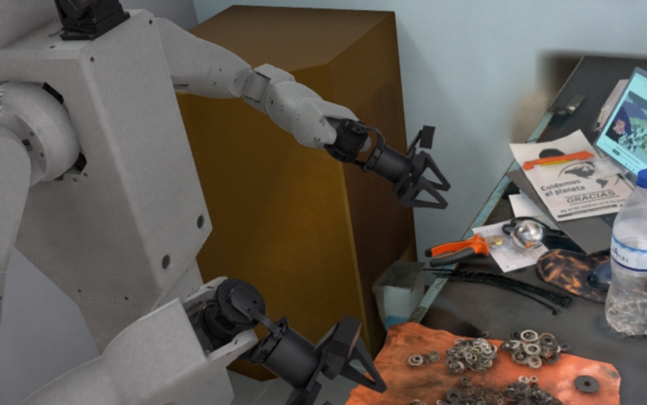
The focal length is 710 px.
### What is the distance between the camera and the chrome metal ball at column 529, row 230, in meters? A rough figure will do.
1.3 m.

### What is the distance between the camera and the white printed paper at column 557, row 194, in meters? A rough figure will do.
1.5 m.

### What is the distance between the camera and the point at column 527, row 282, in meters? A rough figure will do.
1.3 m.

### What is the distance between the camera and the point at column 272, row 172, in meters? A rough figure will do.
2.2 m.

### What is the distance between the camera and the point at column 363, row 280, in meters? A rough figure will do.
2.5 m.

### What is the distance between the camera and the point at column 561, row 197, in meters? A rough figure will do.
1.4 m.

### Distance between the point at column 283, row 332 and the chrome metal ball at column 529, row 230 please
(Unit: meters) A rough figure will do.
0.7 m.

